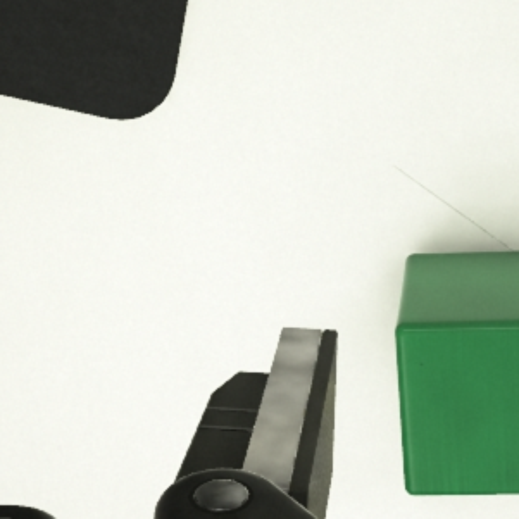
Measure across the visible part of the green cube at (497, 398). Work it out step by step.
Actual size ≈ 6.5 cm
Edge pixels: (493, 252), (500, 494)
Apparent size = sqrt((500 - 493)^2 + (494 - 252)^2) = 242 px
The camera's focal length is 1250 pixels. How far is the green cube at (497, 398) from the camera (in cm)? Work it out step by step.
Distance = focal length * actual size / apparent size = 1250 * 6.5 / 242 = 33.6 cm
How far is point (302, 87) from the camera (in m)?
0.337
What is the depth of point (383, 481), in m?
0.379
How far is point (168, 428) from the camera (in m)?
0.376
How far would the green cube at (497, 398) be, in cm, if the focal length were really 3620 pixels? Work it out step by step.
Distance = focal length * actual size / apparent size = 3620 * 6.5 / 242 = 97.2 cm
